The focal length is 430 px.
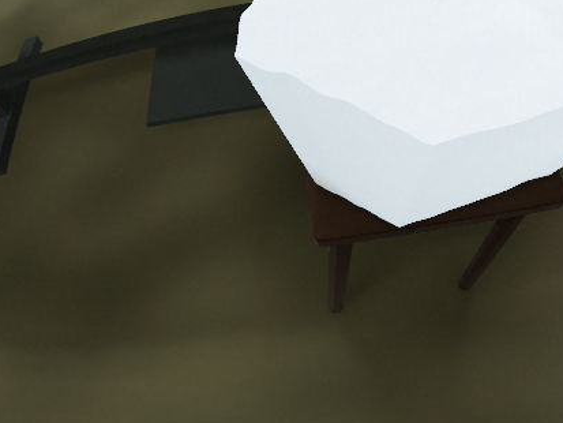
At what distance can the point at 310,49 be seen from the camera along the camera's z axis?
0.21 metres

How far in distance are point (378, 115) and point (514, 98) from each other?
2.75 inches

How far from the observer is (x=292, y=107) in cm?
24.4

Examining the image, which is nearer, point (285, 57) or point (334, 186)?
point (285, 57)

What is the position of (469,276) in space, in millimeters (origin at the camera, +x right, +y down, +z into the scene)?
(304, 109, 657)

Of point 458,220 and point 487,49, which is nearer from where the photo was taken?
point 487,49

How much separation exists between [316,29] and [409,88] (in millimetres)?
62

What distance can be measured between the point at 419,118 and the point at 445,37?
0.183 ft

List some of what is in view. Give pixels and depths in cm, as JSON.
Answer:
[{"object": "stool", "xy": [336, 214], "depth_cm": 39.2}]

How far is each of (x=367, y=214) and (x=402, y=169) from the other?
0.16 meters

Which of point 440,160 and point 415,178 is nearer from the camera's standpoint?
point 440,160

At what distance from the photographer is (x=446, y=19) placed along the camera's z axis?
212 mm

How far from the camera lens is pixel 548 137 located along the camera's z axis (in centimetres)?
22.8

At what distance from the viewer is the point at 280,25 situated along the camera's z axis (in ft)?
0.73

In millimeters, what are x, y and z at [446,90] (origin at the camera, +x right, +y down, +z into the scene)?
(80, -59, 195)

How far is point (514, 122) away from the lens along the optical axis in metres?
0.18

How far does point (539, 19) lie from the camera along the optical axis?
0.20 meters

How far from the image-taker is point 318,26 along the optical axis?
0.22m
